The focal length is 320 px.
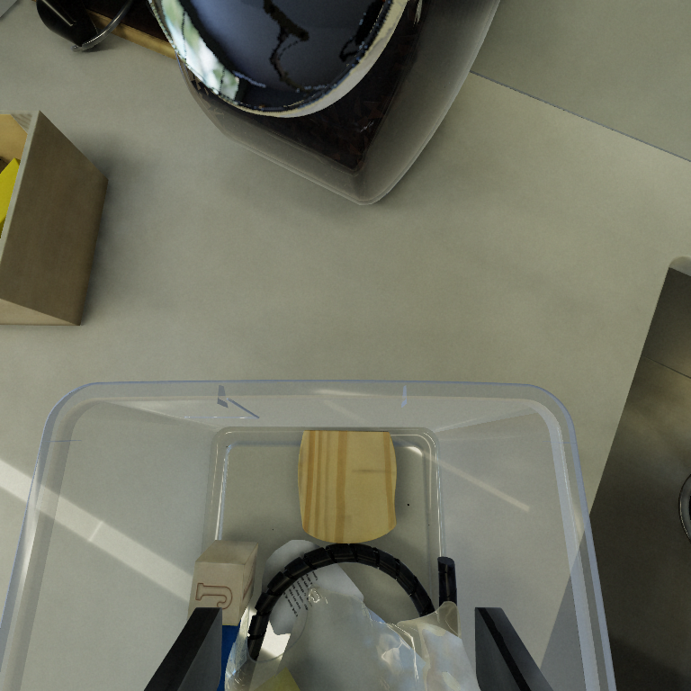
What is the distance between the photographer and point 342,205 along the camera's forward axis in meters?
0.269

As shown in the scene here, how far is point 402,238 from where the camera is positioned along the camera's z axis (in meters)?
0.263

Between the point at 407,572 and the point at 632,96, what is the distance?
1.316 ft

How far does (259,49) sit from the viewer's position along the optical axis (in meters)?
0.139

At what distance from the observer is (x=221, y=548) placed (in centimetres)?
19.6

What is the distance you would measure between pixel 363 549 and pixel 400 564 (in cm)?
2.5

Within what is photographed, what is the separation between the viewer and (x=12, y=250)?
0.193 meters

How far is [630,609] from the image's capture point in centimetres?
35.4

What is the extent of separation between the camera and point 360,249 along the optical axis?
26.1cm

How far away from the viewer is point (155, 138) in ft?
0.924

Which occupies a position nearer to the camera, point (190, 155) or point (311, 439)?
point (311, 439)

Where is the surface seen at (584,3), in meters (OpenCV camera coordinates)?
(0.171, -0.245, 0.230)

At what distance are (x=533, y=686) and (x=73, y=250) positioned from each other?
12.88 inches

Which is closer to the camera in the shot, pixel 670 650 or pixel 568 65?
pixel 568 65

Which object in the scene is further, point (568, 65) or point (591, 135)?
point (591, 135)

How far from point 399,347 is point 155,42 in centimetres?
35.2

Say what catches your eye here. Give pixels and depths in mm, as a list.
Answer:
- black curved tube (278,588): 193 mm
- short black rod (445,587): 190 mm
- wooden block (346,463): 212 mm
- letter block (233,583): 177 mm

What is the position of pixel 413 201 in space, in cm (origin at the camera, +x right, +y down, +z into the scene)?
(5.7, -12.1, 27.1)
